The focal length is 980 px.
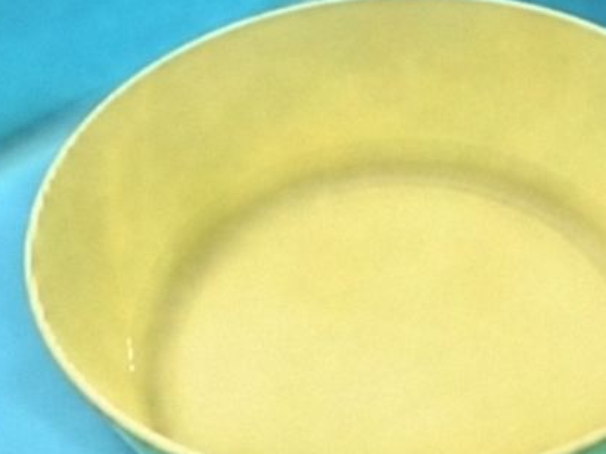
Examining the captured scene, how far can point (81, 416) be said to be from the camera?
0.195 metres

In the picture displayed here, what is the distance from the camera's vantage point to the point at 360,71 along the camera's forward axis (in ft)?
0.712

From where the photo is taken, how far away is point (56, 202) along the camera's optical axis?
176 mm

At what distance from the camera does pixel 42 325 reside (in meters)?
0.150

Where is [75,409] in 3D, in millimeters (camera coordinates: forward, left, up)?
(196, 44, -35)

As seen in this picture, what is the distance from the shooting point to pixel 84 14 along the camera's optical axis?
260mm

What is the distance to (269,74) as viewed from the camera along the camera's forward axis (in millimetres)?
213

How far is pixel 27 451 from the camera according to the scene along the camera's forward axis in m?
0.191

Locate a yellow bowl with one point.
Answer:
(506, 211)

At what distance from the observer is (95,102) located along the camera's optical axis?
273mm
